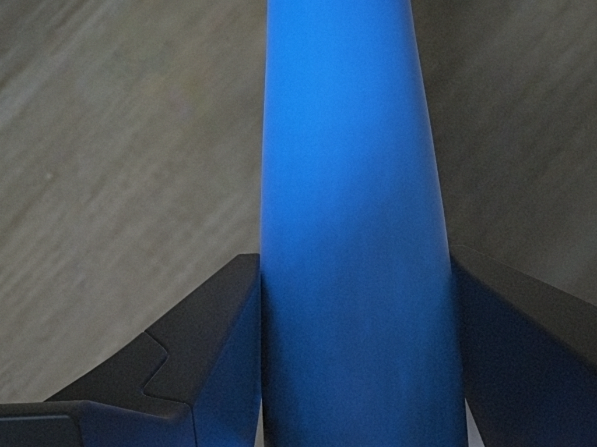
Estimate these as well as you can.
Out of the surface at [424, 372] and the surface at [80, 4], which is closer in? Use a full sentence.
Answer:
Of the surface at [424, 372] and the surface at [80, 4], nearest the camera position is the surface at [424, 372].
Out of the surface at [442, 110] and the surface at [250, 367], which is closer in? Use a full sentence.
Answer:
Of the surface at [442, 110] and the surface at [250, 367], nearest the camera position is the surface at [250, 367].
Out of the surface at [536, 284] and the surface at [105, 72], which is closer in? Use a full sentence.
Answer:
Of the surface at [536, 284] and the surface at [105, 72], nearest the camera position is the surface at [536, 284].
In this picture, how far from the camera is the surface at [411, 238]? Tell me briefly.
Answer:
The camera depth at the surface at [411, 238] is 9.1 cm.
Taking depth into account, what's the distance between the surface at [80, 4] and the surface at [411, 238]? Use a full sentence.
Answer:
The distance separating the surface at [80, 4] and the surface at [411, 238] is roughly 18.8 cm.
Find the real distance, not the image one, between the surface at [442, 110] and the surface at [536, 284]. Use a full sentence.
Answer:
The segment joining the surface at [442, 110] and the surface at [536, 284] has a length of 9.7 cm.
